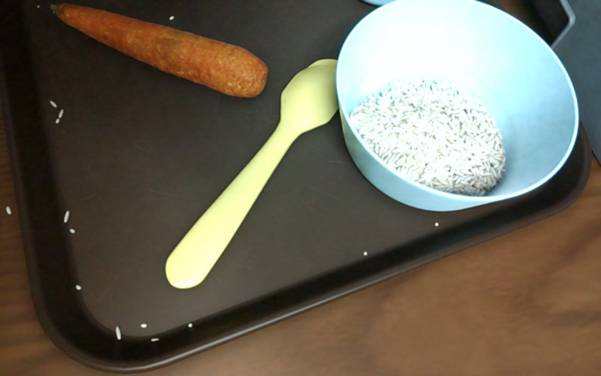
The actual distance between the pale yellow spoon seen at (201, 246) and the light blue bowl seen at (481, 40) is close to 192 millimeters.
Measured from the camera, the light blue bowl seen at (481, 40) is 245 millimeters away.
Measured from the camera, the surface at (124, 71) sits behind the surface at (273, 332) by 47 millimeters.
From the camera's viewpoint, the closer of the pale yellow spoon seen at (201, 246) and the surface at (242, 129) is the pale yellow spoon seen at (201, 246).
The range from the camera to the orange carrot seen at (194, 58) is 235 millimeters.
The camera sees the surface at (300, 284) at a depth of 214 millimeters.
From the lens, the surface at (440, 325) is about 216 millimeters away.
